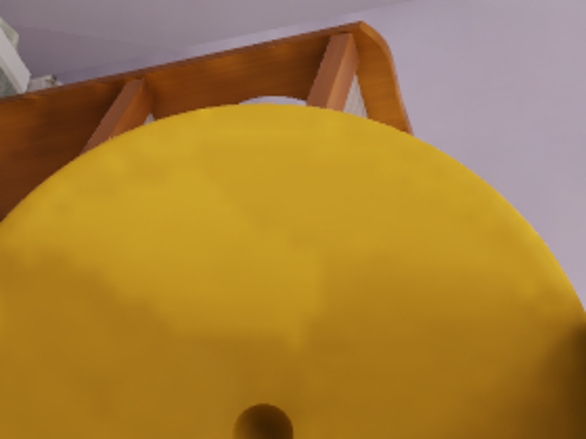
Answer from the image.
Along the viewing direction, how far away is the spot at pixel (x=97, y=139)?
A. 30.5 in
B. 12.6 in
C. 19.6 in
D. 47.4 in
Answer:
A
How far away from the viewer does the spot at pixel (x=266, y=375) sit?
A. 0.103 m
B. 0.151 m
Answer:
B
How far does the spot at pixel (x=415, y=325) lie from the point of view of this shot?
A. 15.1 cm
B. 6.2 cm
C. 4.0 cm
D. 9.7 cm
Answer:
A
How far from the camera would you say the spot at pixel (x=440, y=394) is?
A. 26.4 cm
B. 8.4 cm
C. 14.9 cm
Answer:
C
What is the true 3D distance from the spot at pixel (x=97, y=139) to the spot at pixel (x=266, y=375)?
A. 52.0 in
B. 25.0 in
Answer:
B
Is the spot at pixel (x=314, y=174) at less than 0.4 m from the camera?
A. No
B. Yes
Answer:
B
